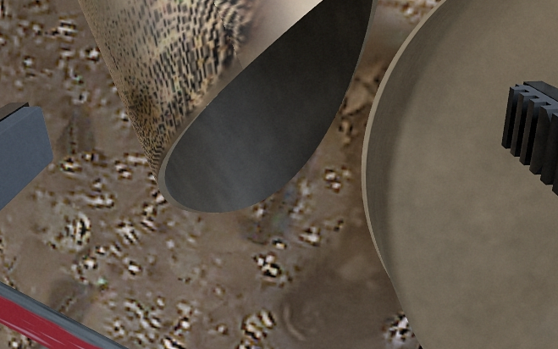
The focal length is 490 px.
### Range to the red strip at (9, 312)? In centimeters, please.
23.6 cm

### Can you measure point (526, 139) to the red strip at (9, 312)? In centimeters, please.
23.6 cm

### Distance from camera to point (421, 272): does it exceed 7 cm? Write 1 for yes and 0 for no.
1

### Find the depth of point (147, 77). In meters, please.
0.130 m

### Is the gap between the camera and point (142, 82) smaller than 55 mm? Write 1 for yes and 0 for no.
0

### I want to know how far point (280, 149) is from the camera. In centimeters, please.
20.1 cm

